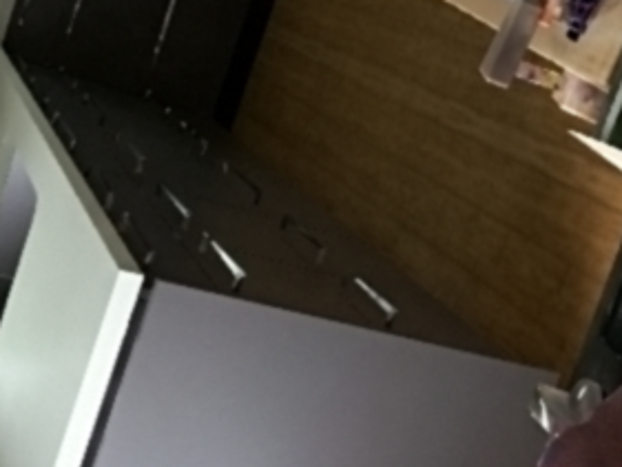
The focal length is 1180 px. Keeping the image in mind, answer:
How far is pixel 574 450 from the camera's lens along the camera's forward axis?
1.886 ft

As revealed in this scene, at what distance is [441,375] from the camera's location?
6.560 ft

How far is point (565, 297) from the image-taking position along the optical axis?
2.29 metres

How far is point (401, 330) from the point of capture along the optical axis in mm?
2137

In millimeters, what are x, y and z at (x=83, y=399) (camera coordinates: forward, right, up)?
(1844, -350, -256)

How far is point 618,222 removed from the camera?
2197 millimetres

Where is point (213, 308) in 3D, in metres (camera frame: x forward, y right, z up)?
(1.826, -0.149, -0.116)

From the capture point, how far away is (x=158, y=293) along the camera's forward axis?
1.79m

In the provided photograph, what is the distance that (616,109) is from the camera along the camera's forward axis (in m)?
0.52

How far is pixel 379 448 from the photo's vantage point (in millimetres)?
2001

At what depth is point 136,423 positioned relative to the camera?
1.84 meters
